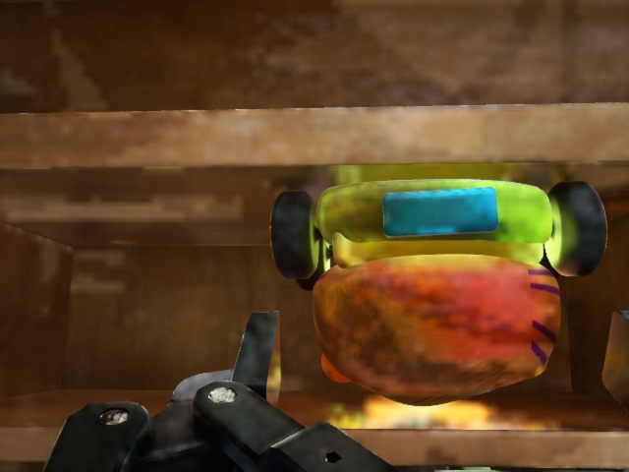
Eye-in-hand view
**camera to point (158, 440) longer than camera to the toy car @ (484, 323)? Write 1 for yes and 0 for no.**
0

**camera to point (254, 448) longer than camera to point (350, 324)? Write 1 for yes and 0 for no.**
0

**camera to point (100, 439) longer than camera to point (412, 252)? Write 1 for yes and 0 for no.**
0

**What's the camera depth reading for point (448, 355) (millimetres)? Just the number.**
155

